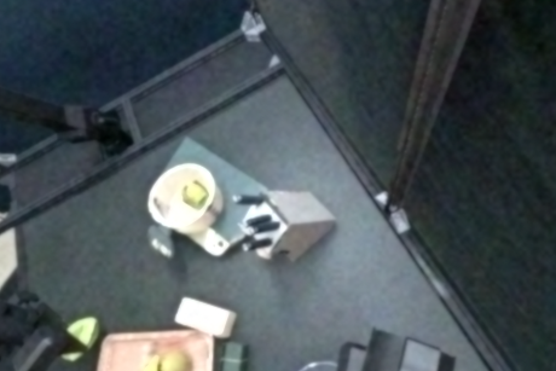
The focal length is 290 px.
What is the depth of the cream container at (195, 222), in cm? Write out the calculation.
Actual size ≈ 14.8 cm
Opposite edges: (148, 232), (212, 178)
Size in the image = √((212 − 148)² + (232 − 178)²) = 84 px
Distance = focal length × actual size / size in the image = 290 × 14.8 / 84 = 51.1 cm
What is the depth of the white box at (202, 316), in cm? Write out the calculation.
Actual size ≈ 9.4 cm
Opposite edges: (180, 309), (231, 326)
Size in the image = √((231 − 180)² + (326 − 309)²) = 54 px
Distance = focal length × actual size / size in the image = 290 × 9.4 / 54 = 50.5 cm
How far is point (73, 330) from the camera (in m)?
0.497
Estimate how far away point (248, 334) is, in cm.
49.5
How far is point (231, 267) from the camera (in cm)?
54.1
